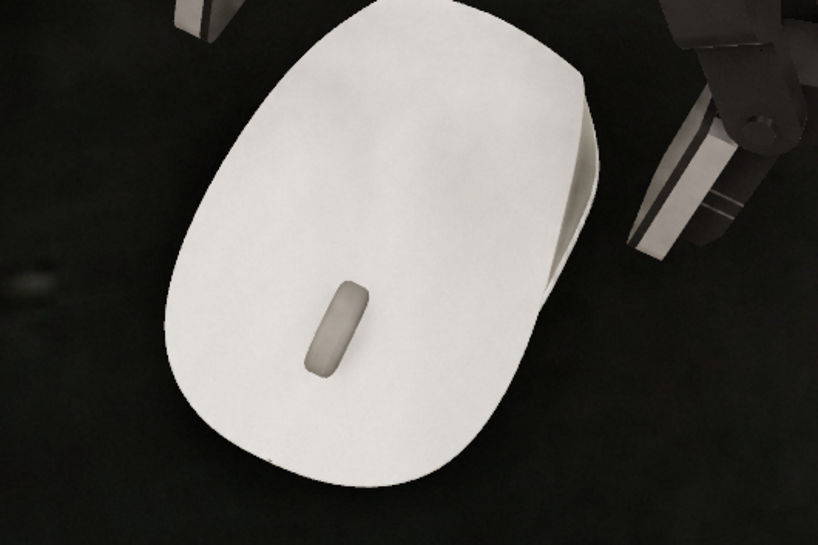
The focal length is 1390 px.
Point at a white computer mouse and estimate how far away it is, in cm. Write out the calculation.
Position in the image: (436, 196)
Opposite edges: (270, 463), (493, 16)
Size in pixels = √((493 − 270)² + (463 − 16)²) = 500 px
Actual size ≈ 8.9 cm
Depth = focal length × actual size ÷ size in pixels = 1390 × 8.9 ÷ 500 = 24.7 cm
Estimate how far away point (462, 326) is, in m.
0.229
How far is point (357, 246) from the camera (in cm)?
22.7
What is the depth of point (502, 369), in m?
0.233
